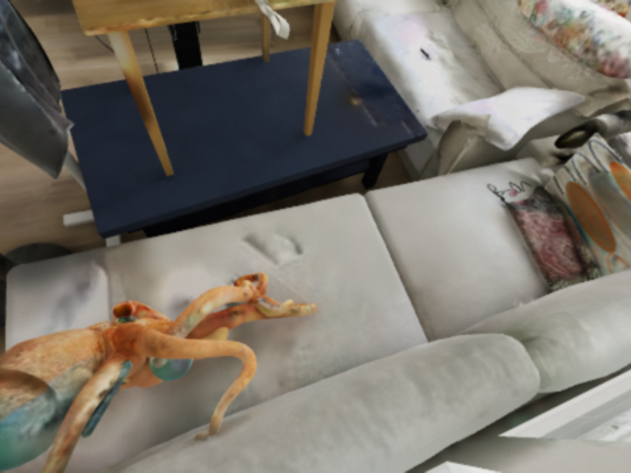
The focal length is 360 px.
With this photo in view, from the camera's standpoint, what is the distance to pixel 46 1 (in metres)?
2.119

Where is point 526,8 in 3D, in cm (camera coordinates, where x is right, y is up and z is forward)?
(95.5, 103.2, 157.6)

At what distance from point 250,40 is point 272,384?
2.009 m

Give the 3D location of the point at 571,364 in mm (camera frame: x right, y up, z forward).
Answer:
(504, -252, 680)

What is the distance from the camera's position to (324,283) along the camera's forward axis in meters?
1.078

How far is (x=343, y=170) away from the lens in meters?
1.634

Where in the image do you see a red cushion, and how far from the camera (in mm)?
[556, 230], 1204 mm

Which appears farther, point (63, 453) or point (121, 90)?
point (121, 90)

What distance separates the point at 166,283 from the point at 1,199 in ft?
3.396

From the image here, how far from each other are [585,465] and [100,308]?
107.2 cm

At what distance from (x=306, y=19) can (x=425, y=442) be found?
249.5 centimetres

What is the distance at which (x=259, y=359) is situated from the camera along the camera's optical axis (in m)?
0.962

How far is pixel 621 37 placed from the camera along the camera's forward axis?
4.317 ft

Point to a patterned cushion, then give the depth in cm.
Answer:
[602,213], 119.1 cm

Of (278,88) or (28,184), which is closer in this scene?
(278,88)

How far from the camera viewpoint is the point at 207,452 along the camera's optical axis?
601 mm

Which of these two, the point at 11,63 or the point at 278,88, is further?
the point at 278,88

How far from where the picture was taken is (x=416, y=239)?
3.899ft

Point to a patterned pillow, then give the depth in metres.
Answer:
(594, 26), 1.383 metres

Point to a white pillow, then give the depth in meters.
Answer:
(537, 103), 1.387 meters

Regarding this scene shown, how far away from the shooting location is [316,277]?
108.2 centimetres
